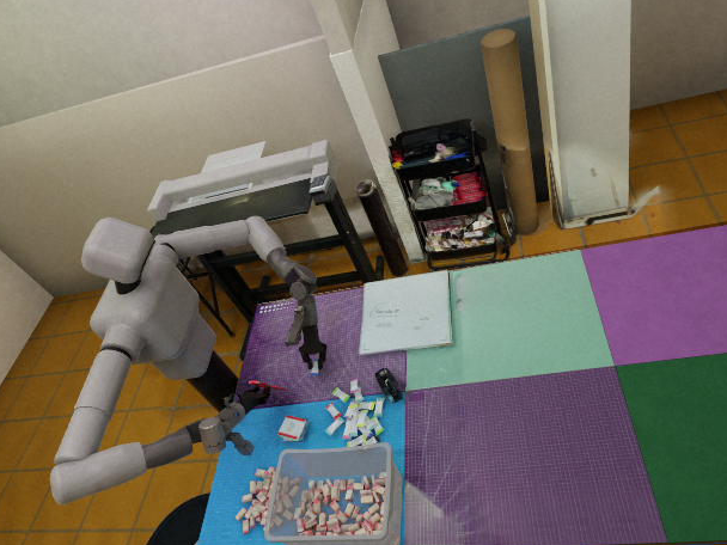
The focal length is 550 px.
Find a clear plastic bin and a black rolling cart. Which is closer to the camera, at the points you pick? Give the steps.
Clear plastic bin: at (294, 467), depth ≈ 150.7 cm
Black rolling cart: at (446, 181), depth ≈ 285.2 cm
Comparison: 150.7 < 285.2
Closer: clear plastic bin
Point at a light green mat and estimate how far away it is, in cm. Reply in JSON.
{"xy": [519, 301], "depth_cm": 175.6}
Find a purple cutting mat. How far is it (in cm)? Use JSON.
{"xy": [665, 308], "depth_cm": 158.1}
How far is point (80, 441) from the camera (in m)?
1.278
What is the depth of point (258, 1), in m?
2.377
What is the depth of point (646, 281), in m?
1.663
